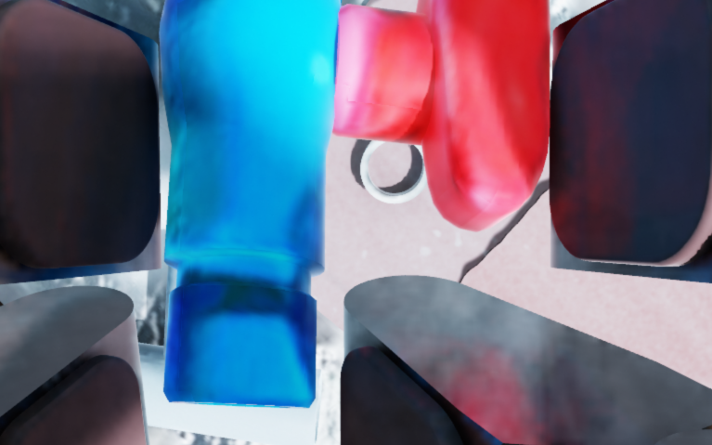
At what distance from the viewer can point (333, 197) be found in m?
0.233

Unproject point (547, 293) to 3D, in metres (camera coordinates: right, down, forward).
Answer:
(0.058, 0.022, 0.236)

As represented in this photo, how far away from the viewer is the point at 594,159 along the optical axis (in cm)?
9.3

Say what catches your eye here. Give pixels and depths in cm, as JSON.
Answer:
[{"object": "small grey ring", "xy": [414, 188], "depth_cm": 22.6}, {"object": "blue plastic water tap", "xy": [484, 130], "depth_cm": 9.9}]

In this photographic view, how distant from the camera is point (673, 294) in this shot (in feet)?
0.773

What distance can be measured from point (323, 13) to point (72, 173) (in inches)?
1.55

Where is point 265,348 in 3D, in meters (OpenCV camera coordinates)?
(-0.011, 0.015, 0.087)

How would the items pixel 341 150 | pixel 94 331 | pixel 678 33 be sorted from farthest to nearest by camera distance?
pixel 341 150 → pixel 94 331 → pixel 678 33

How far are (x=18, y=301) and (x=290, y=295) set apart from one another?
0.048 metres

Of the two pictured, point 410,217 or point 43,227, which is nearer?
point 43,227

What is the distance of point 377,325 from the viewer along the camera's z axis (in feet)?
0.343

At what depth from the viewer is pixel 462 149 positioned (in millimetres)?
98

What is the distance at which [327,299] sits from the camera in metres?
0.237

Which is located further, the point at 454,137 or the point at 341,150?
the point at 341,150

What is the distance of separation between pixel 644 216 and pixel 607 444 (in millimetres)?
24

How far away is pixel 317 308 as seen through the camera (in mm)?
237

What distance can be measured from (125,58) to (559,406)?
0.067 m

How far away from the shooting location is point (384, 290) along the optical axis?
116mm
